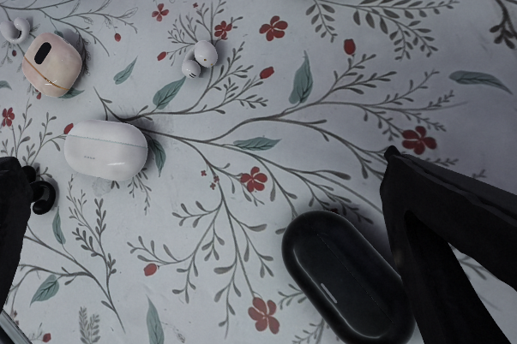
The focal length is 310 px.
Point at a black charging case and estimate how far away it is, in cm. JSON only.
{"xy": [353, 303], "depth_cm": 13.6}
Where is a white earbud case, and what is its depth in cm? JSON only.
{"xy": [94, 145], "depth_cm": 21.1}
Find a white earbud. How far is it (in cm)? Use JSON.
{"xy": [205, 53], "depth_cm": 19.8}
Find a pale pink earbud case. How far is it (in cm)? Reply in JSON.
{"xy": [45, 52], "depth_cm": 25.0}
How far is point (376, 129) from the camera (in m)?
0.166
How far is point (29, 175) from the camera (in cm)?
25.5
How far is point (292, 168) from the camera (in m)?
0.180
